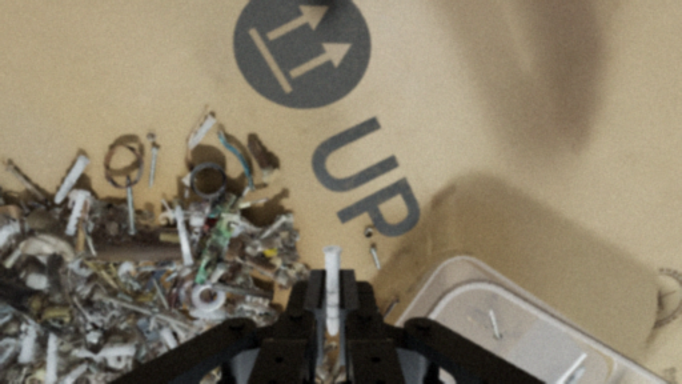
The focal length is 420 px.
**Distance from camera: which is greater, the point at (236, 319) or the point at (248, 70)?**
The point at (248, 70) is the more distant one.

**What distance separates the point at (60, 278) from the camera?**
It's about 11.3 in away.

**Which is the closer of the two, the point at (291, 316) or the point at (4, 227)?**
Should be the point at (291, 316).

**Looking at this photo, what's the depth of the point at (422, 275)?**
Somewhere near 11.8 in.

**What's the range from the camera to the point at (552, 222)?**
The camera is 11.6 in from the point at (552, 222).

